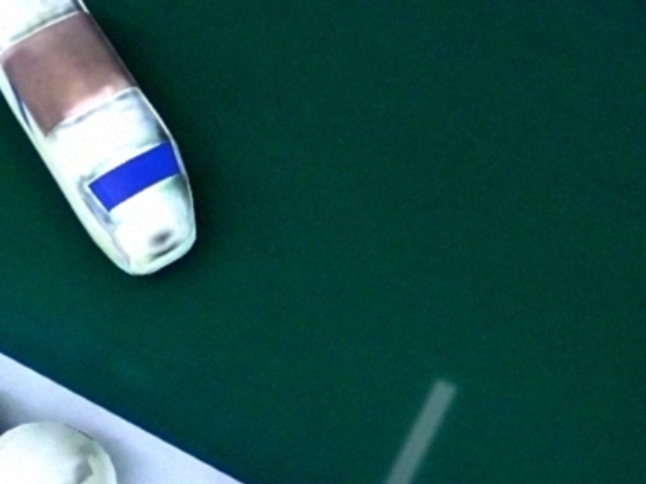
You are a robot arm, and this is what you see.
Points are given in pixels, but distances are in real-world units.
<question>Measure the straight-line distance from the spot at (302, 133) to the spot at (497, 192). Say it as you would aloud.</question>
<answer>Fifty-eight millimetres</answer>
<question>Not the pixel distance, the real one: how far is the spot at (56, 168) from the spot at (333, 312)? Say it as you would aloud.</question>
<answer>Eighty-four millimetres</answer>
<question>For the spot at (537, 91) and the spot at (143, 428), how much farther from the camera is the first? Say it as you would aloud.</question>
<answer>Fifty-four millimetres</answer>
<question>How far do you reckon the spot at (432, 332) is from the spot at (537, 91)? Say it as you would aloud.</question>
<answer>Eighty-three millimetres</answer>
